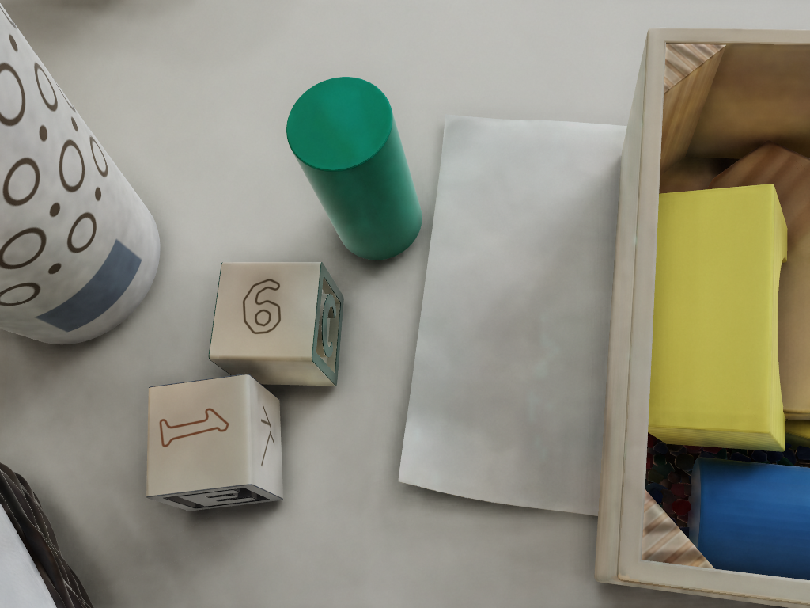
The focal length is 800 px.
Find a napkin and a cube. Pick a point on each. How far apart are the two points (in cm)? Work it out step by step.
Napkin: pixel (476, 435), depth ≈ 23.1 cm
Cube: pixel (289, 316), depth ≈ 22.5 cm
Difference across the image ≈ 6.4 cm
Depth difference = 23.1 - 22.5 = 0.6 cm
Total distance = sqrt(difference across the image^2 + depth difference^2) = sqrt(6.4^2 + 0.6^2) = 6.4 cm
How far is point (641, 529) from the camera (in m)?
0.162
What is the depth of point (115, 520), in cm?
24.4
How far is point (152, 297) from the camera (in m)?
0.268
